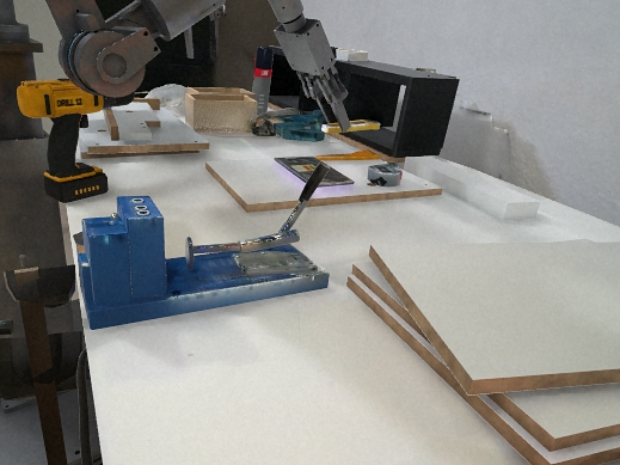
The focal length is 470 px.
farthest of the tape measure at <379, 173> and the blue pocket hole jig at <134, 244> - The tape measure.
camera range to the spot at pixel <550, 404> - 37 centimeters.
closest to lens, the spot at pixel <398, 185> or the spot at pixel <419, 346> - The spot at pixel <419, 346>.
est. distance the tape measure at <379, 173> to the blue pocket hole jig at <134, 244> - 53 centimeters.
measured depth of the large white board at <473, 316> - 44 centimeters.
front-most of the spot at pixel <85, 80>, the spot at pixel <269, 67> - The spot at pixel <85, 80>.
